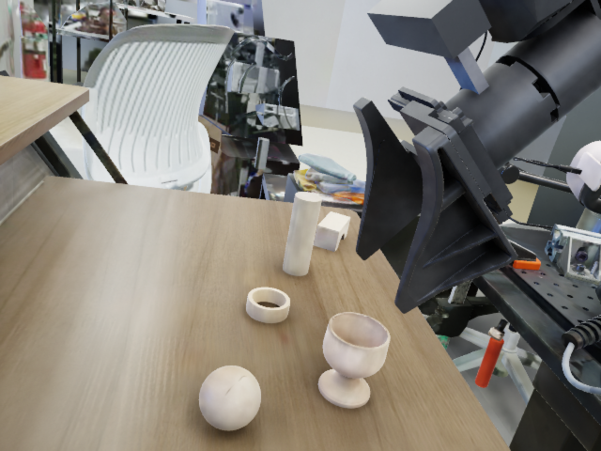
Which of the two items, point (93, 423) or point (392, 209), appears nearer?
point (93, 423)

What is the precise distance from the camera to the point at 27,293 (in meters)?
0.437

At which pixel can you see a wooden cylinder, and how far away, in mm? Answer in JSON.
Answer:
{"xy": [303, 229], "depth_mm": 528}

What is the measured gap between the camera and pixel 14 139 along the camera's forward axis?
1.357 ft

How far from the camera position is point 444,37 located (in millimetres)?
254

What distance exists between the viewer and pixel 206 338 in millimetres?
422

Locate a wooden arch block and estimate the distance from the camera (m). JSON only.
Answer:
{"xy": [333, 221], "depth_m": 0.645}

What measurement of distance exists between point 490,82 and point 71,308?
1.227 ft

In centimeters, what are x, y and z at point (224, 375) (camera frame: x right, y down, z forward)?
(-4.9, 9.8, 32.4)

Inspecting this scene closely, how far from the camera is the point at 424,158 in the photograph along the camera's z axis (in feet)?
0.897

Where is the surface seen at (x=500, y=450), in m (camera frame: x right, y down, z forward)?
(0.146, 0.164, 0.361)

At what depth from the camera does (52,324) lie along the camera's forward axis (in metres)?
0.404

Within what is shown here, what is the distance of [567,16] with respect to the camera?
1.006ft

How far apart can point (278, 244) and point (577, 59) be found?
395mm

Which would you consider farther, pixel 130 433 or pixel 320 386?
pixel 320 386

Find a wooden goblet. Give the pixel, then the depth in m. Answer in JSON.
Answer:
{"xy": [342, 387], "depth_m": 0.378}

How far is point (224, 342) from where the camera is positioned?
16.59 inches

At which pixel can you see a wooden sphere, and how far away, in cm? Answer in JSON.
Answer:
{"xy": [226, 401], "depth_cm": 31.4}

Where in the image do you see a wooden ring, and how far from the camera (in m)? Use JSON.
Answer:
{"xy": [265, 293], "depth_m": 0.486}

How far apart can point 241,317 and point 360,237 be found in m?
0.146

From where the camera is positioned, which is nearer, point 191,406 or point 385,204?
point 191,406

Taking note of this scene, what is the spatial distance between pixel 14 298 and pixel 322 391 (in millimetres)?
275
